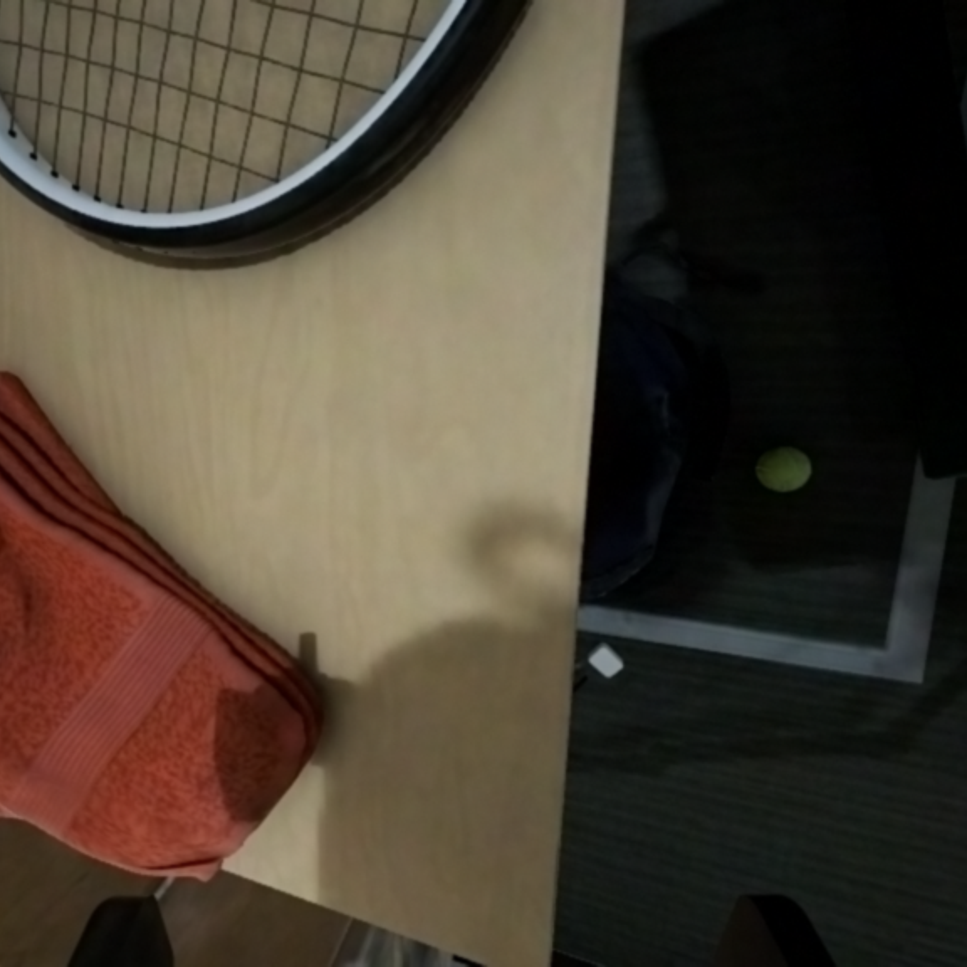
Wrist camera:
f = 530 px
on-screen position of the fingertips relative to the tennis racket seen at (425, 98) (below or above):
below
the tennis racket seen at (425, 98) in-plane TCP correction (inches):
left: 0.1, up: 5.5
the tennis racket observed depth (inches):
5.9
